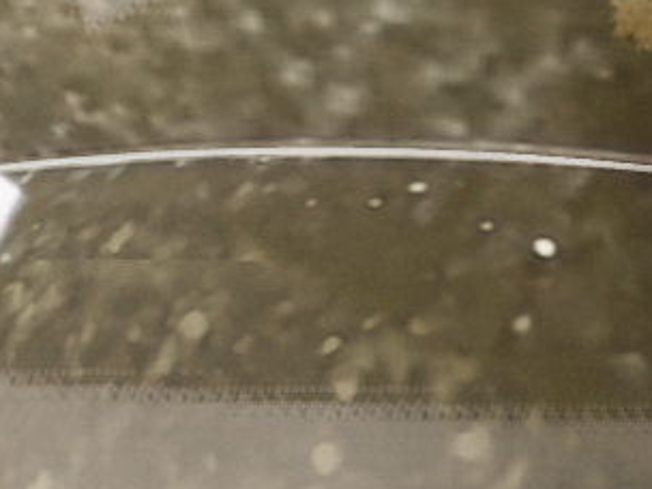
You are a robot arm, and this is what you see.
Need depth of the spot at pixel x=239, y=63 from the camera. Measure in centimeters. Close to 18.5 cm.
Range to the spot at pixel x=101, y=125, in centimeters? I'd estimate 21.3 cm.
What distance is there between the spot at pixel x=638, y=138 and the spot at pixel x=63, y=54, in centimeters? That's roughly 18.9 cm.
What's the distance from my viewpoint to the spot at pixel x=84, y=9, in centimeters? Around 17.4 cm.
